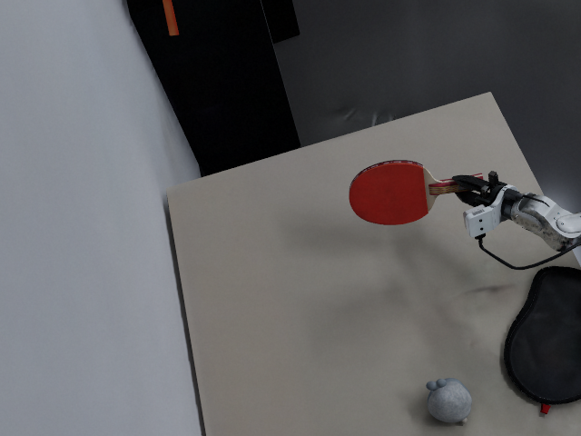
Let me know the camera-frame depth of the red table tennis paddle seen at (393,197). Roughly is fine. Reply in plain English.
The distance between the camera and the red table tennis paddle seen at (393,197) comes out to 1.6 m.
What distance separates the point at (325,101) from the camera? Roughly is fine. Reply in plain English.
From where the picture was taken, the point at (325,101) is about 3.0 m away.
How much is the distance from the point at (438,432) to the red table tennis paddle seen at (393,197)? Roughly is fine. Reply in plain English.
The actual distance between the point at (438,432) and the red table tennis paddle seen at (393,197) is close to 0.4 m.
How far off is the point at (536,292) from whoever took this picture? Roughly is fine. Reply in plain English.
From the lens, the point at (536,292) is about 1.6 m away.
